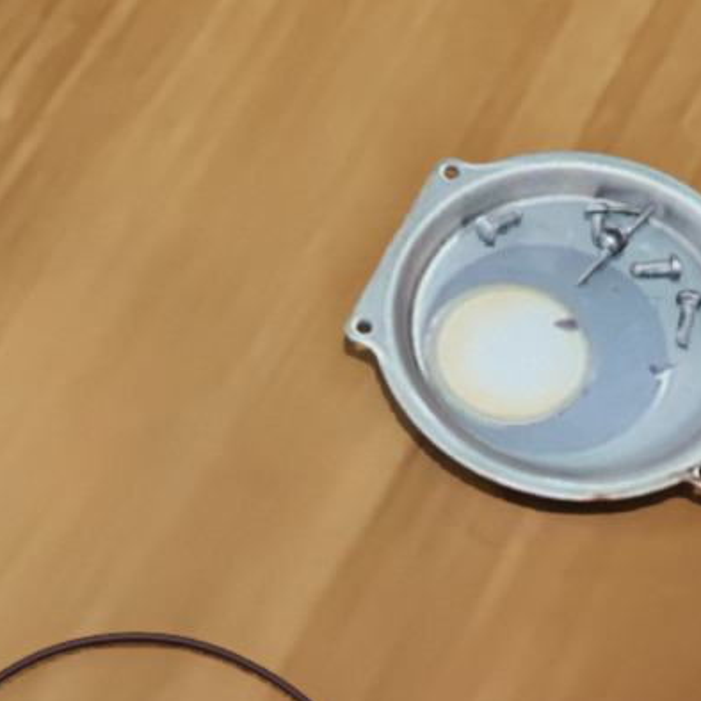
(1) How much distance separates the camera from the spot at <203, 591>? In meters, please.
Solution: 0.27 m
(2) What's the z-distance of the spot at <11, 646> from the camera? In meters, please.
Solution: 0.26 m
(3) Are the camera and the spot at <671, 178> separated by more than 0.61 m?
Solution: no
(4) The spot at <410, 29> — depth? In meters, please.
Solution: 0.31 m
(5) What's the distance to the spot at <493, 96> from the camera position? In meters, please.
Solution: 0.30 m
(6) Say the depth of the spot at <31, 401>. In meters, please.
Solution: 0.28 m
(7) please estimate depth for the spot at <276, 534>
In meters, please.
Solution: 0.27 m
